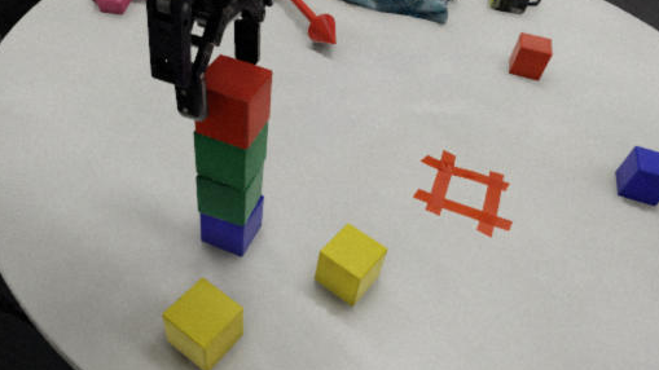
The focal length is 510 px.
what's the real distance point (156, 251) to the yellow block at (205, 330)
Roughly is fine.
~14 centimeters
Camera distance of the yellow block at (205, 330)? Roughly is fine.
It's about 42 centimeters away.
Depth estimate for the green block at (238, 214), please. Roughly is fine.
The camera is 48 centimeters from the green block at (238, 214).
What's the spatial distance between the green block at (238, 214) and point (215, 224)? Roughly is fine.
Close to 4 centimeters.
